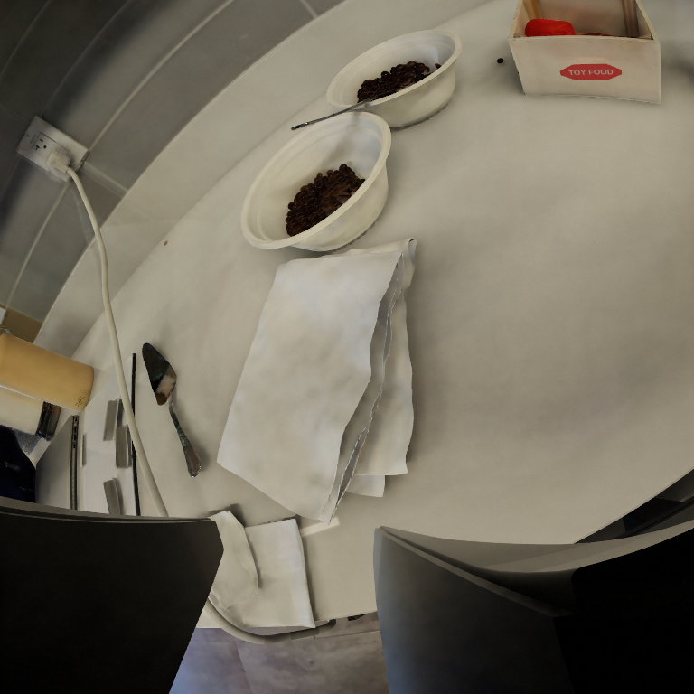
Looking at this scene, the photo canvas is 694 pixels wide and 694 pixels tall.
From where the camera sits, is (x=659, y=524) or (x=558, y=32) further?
(x=558, y=32)

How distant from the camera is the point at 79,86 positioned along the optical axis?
1.018 feet

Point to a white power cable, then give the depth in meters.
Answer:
[135, 430], 0.287 meters

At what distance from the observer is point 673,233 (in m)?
0.15

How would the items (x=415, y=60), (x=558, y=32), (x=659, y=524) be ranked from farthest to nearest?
(x=415, y=60) > (x=558, y=32) > (x=659, y=524)

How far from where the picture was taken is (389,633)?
1.91 inches

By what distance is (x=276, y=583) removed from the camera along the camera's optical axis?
8.59 inches

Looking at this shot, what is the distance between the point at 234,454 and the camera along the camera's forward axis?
252 millimetres

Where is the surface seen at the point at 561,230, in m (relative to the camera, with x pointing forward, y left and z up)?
(0.199, -0.141, 0.076)

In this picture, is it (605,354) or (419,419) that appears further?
(419,419)

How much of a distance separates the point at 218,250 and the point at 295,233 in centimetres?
16.0

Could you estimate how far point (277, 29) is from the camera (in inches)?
13.96

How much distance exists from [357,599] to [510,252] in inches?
9.63

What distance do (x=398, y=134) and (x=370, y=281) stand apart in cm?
20.3

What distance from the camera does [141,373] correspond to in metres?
0.43

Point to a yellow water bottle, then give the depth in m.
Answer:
[72,388], 0.502 m

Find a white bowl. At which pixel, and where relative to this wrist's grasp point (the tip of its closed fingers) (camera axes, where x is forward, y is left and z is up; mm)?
[286, 171], offset (248, 48, 221)

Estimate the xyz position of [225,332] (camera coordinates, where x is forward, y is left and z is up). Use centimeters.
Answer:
(34.9, 12.3, 1.5)

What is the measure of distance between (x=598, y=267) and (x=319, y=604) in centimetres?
28.1

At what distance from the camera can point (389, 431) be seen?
0.21 metres

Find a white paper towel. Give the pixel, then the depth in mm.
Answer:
(326, 354), 243 mm
